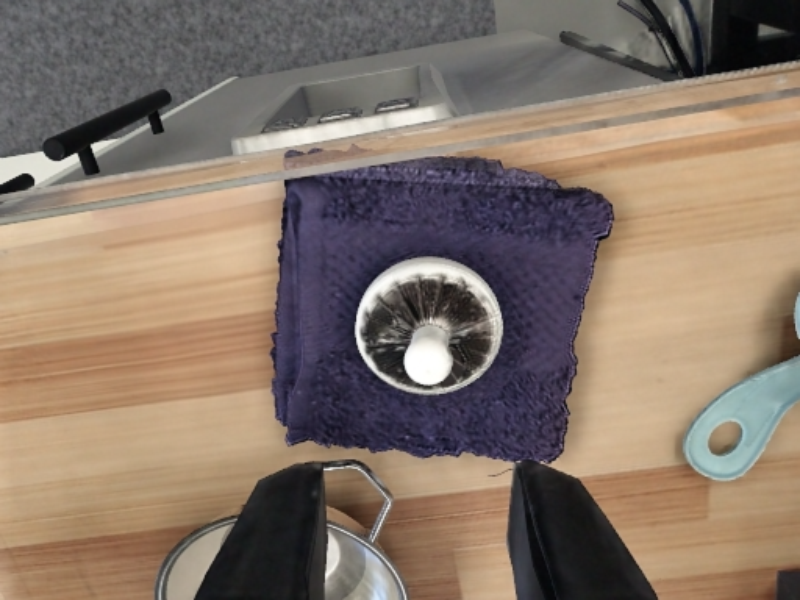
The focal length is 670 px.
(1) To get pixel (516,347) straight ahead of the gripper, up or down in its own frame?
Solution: In the gripper frame, pointing straight at pixel (516,347) requires the gripper to move down.
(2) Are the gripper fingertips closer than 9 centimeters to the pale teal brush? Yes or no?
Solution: no
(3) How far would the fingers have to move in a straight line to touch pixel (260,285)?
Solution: Distance is 11.8 centimeters.
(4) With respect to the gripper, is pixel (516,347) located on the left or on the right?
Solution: Right, I think.
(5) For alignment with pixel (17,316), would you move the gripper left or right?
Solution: Looks like left.
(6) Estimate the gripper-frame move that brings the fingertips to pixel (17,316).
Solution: Move the gripper 13.8 centimeters left, 1.2 centimeters down and 10.7 centimeters forward.
